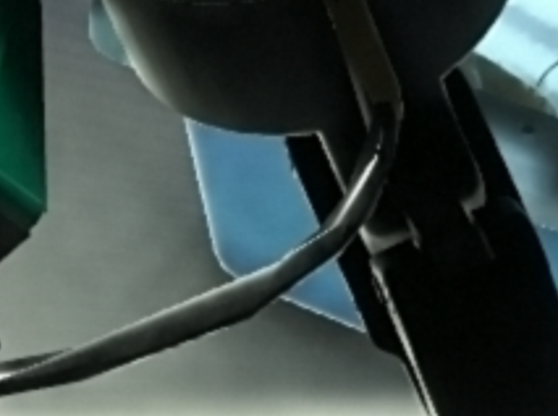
Operator: The spot at pixel (305, 299) from the spot at pixel (216, 3), distance?
Options: 14.5 inches | 9.0 inches | 5.6 inches | 3.5 inches
Robot: 14.5 inches
Operator: What's the camera's distance to the spot at pixel (305, 299)?
Options: 55.1 inches | 36.1 inches
Robot: 36.1 inches
Operator: distance from camera to the spot at pixel (389, 273)?
Options: 82.1 inches | 53.1 inches | 22.2 inches | 34.3 inches
Robot: 22.2 inches
